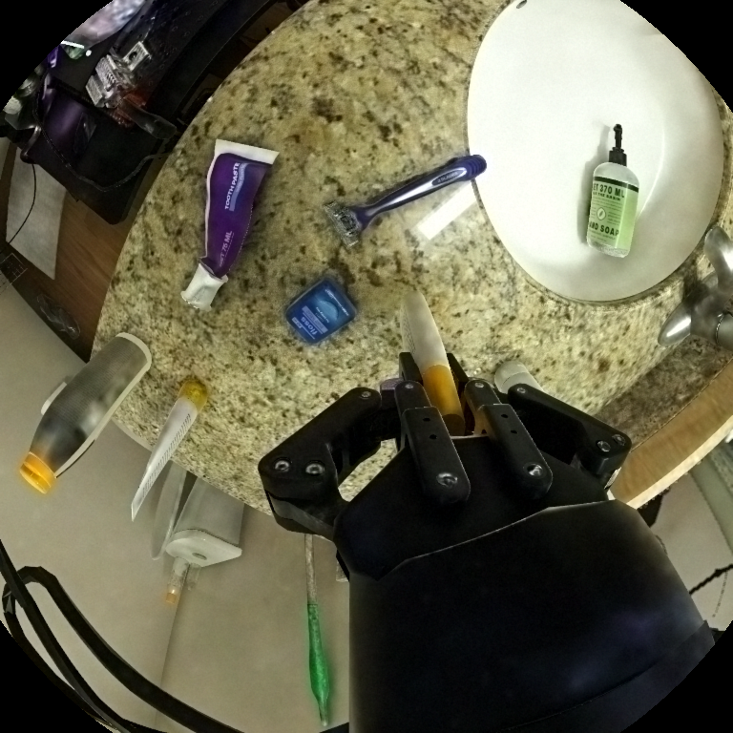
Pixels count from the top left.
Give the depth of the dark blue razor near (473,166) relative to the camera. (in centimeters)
17.9 cm

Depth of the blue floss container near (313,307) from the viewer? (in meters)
0.243 m

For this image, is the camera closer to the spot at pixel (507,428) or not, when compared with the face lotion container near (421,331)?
Yes

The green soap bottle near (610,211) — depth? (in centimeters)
26.8 cm

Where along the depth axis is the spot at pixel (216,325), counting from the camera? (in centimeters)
27.2 cm

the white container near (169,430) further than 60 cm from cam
No

